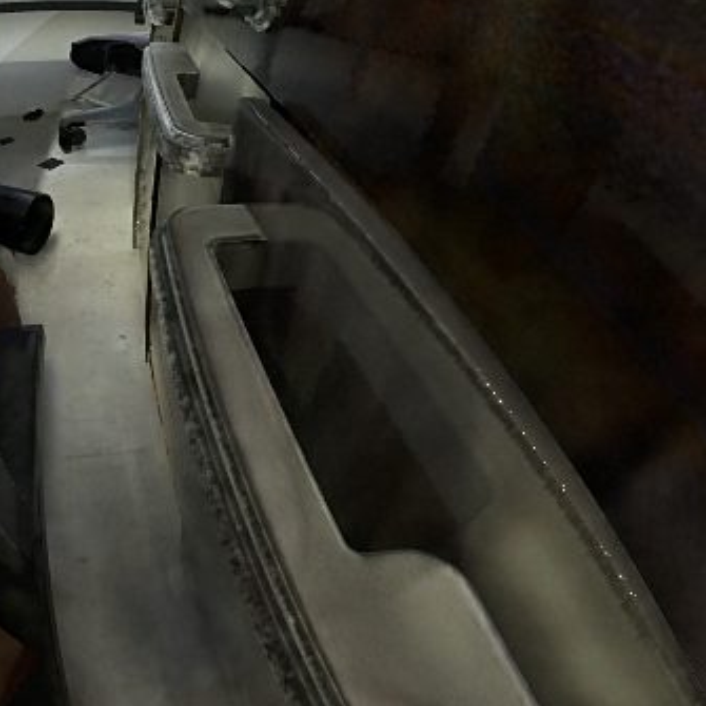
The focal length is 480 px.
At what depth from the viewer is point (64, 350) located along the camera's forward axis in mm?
590

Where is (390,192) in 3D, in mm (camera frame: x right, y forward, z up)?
(9, 101, 35)

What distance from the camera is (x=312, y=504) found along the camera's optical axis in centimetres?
8.4

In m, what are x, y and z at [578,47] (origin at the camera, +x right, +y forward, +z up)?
(0.034, 0.055, 0.044)

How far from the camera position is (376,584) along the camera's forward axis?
7.6 cm

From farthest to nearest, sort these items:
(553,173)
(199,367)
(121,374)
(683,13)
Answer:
(121,374)
(199,367)
(553,173)
(683,13)

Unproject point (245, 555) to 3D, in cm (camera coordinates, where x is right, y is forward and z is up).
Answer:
(-1.8, 7.7, -3.5)

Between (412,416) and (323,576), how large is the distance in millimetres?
35

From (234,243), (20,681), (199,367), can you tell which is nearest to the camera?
(199,367)

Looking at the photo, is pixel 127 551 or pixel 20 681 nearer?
pixel 20 681

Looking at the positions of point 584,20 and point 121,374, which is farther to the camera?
point 121,374

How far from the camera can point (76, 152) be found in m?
1.00

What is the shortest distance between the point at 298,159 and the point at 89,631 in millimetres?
472

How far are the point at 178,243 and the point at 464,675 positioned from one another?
0.12 m

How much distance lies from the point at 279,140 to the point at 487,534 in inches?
4.46

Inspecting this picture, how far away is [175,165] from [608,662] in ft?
0.71

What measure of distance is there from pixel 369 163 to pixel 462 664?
0.346 feet

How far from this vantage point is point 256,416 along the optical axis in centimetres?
9.4

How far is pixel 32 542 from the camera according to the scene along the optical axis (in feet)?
1.19

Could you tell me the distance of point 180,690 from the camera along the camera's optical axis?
1.177 ft

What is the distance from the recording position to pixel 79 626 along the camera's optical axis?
36.4 centimetres

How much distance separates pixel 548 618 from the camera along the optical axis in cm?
6.6
